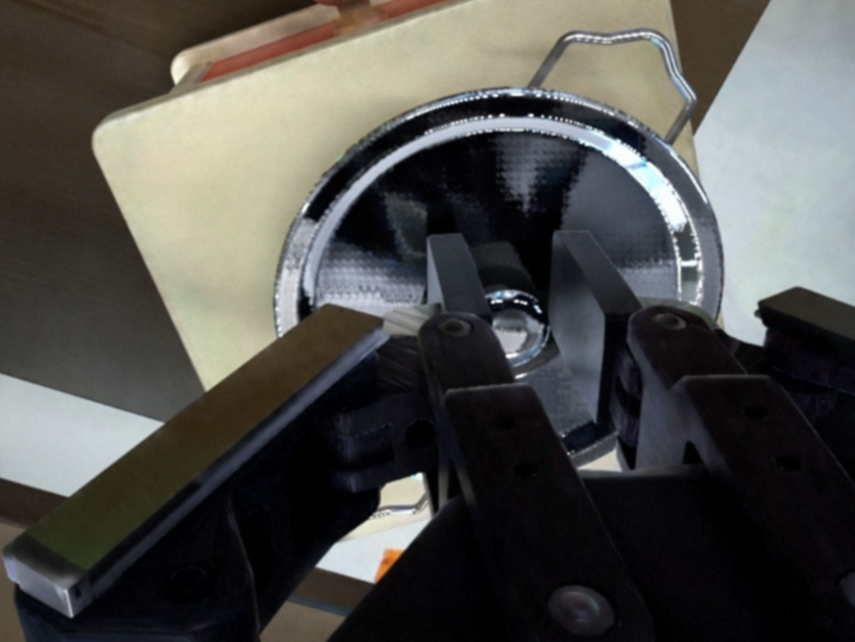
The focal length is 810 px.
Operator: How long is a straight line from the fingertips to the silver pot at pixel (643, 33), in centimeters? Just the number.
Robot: 6.0
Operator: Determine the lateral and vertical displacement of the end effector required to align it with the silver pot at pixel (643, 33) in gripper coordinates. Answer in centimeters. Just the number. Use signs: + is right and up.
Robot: 3.0, 4.6
